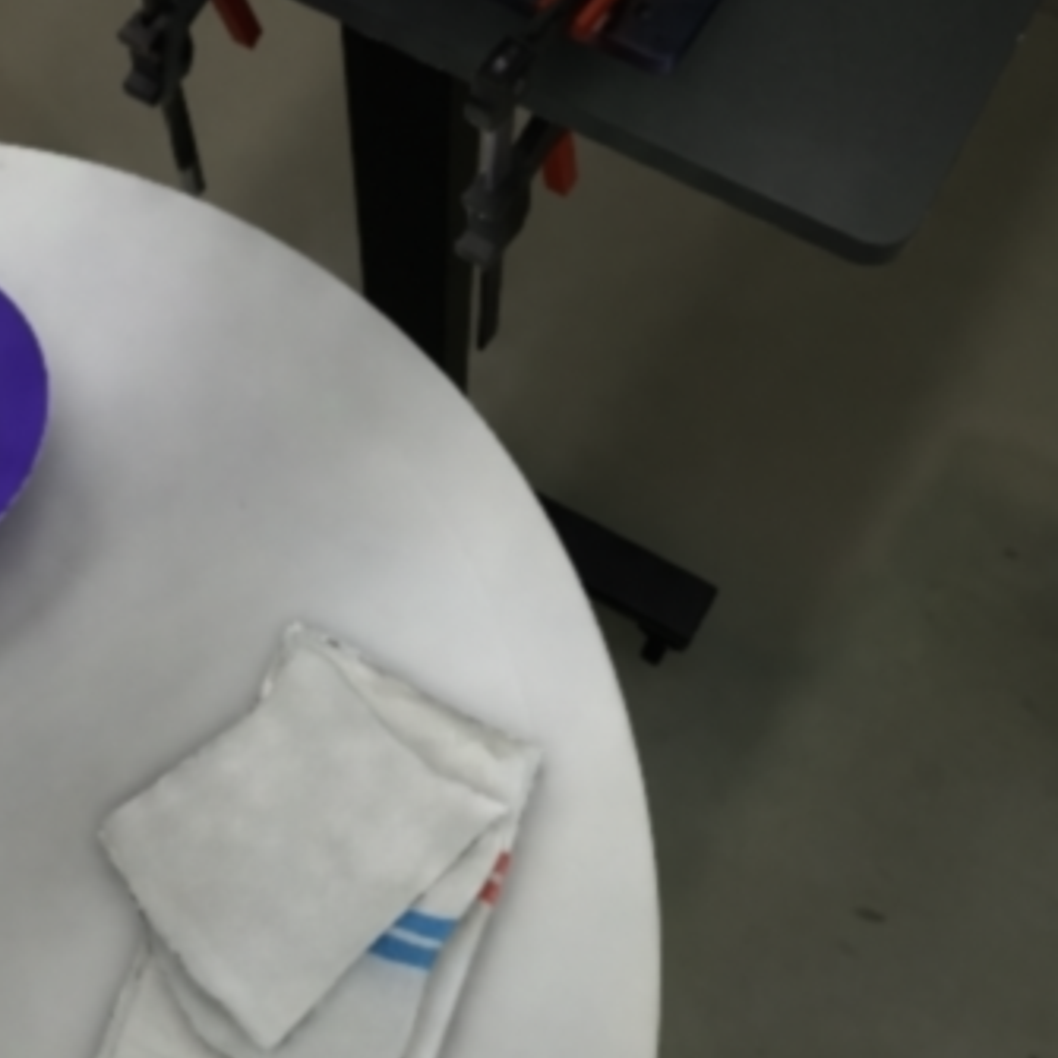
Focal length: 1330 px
Prompt: would the white towel at pixel [355, 854] be more than 7 centimeters across
[A] No
[B] Yes
Response: [B]

Prompt: How far does the camera sit from the white towel at pixel [355, 854]?
[A] 177.7 centimeters
[B] 105.5 centimeters
[C] 62.6 centimeters
[D] 37.2 centimeters
Response: [C]

